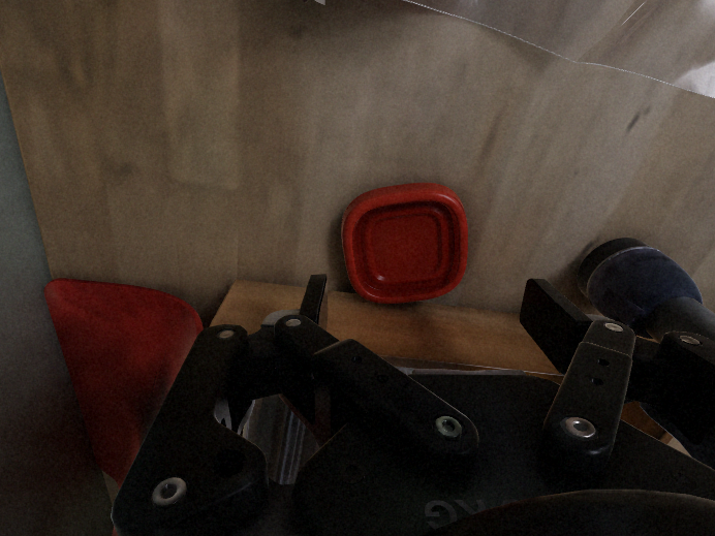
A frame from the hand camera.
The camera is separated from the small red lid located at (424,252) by 8.1 inches.
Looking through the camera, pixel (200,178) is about 7.5 inches away.
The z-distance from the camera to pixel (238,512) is 2.6 inches.
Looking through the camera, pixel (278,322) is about 4.4 inches away.
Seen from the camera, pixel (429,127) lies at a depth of 7.0 inches.
